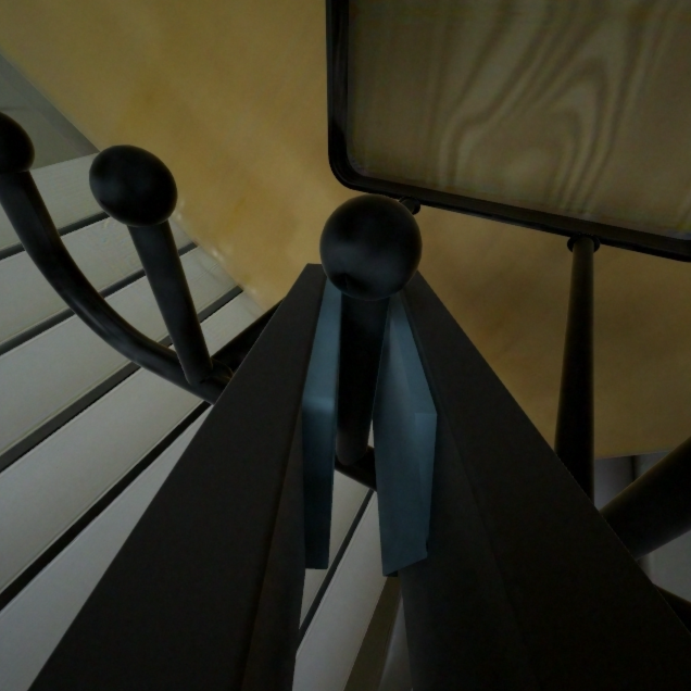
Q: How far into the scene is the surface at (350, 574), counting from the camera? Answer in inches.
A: Approximately 15.6 in
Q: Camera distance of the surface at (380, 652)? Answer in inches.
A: Approximately 19.2 in
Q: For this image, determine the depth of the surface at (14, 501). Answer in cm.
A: Approximately 26.8 cm
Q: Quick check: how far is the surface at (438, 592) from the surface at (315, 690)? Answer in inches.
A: Approximately 17.4 in
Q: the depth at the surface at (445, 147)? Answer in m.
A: Approximately 0.183 m
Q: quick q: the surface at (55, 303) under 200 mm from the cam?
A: No
